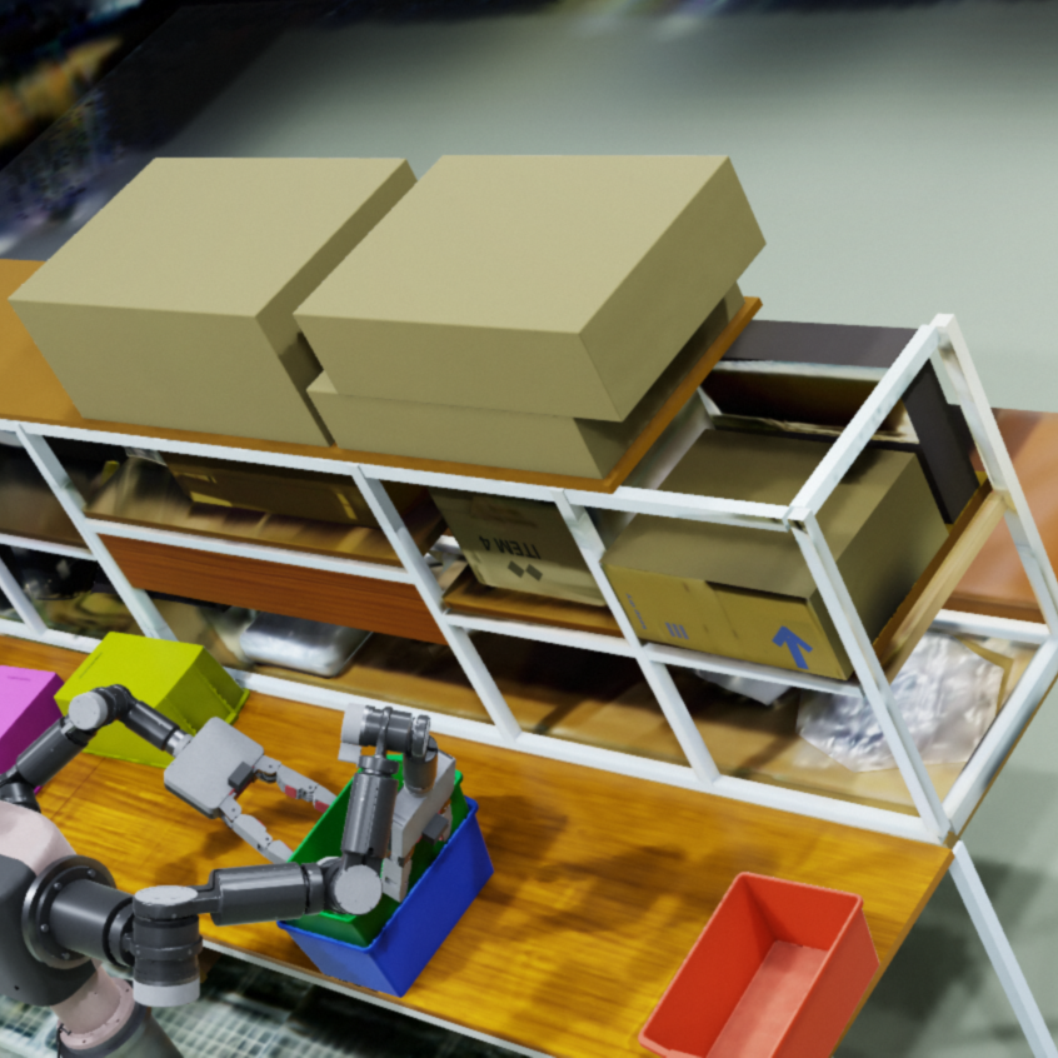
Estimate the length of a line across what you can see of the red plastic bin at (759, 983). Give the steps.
Physical size ~ 24.3 cm
Edges: (696, 940), (846, 1024)
Size in pixels = sqrt((846 - 696)**2 + (1024 - 940)**2) = 172 px
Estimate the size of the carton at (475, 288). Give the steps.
Physical size ~ 65.0 cm
Edges: (316, 288), (730, 288)
Size in pixels = 730 - 316 = 414 px
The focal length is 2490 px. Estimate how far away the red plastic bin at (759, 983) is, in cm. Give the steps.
Depth = focal length * physical size / size in pixels = 2490 * 24.3 / 172 = 351.8 cm
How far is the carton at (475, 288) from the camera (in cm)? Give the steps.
Depth = focal length * physical size / size in pixels = 2490 * 65.0 / 414 = 390.9 cm
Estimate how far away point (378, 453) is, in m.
3.985
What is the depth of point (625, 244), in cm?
357.8
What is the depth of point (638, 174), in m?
3.727
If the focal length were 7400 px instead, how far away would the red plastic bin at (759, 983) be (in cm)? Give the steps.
Depth = focal length * physical size / size in pixels = 7400 * 24.3 / 172 = 1045.5 cm
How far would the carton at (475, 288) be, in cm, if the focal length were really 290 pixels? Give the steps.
Depth = focal length * physical size / size in pixels = 290 * 65.0 / 414 = 45.5 cm
